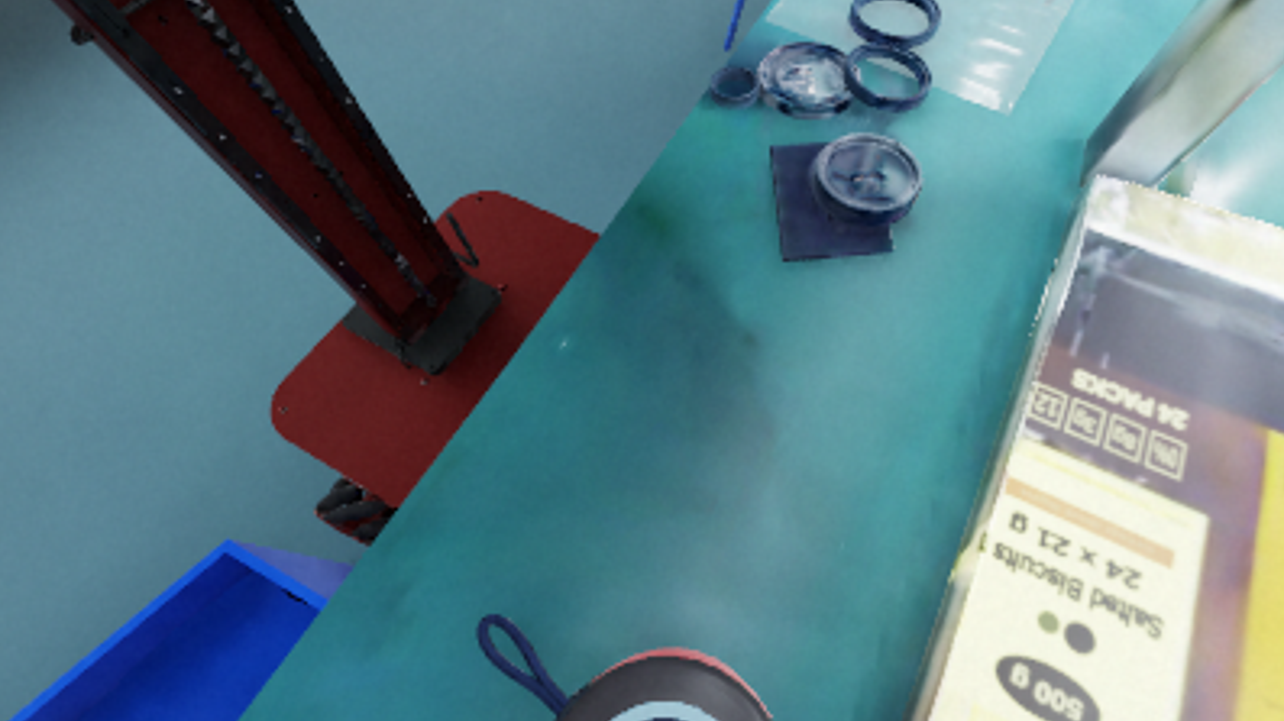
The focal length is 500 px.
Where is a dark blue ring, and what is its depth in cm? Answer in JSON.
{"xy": [871, 37], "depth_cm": 38.3}
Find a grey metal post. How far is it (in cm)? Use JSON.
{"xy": [1182, 88], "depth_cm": 27.3}
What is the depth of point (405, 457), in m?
0.718
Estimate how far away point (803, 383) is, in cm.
28.4
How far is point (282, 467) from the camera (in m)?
1.060
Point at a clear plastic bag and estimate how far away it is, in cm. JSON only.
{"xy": [997, 33], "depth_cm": 39.0}
